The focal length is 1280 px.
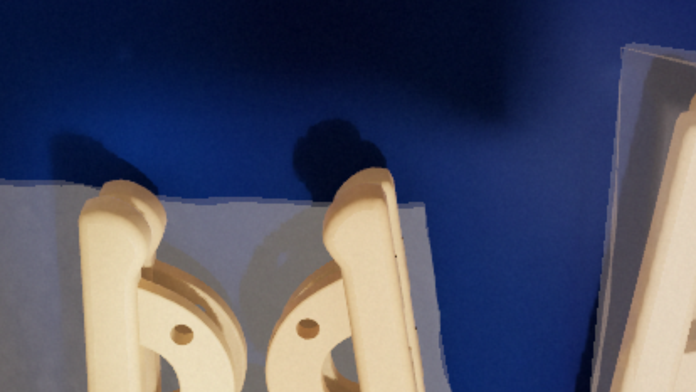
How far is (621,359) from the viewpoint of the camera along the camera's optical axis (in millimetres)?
248

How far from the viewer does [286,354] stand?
0.243 m

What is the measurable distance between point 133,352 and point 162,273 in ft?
0.053

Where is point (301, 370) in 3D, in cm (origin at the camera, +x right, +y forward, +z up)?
(-0.9, 24.4, -3.3)

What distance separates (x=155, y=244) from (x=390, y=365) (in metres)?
0.050

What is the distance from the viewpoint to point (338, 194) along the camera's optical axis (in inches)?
9.50

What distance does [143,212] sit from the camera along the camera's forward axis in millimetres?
239

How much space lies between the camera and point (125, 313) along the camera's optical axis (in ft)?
0.777

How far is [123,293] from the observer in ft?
0.771

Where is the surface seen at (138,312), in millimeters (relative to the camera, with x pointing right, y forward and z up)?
(-39, 239, -22)

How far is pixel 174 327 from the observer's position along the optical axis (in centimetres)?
25.1

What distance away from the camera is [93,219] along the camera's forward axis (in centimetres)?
22.9

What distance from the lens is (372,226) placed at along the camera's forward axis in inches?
9.02

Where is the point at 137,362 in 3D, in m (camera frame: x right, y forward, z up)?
(-0.040, 0.242, -0.032)
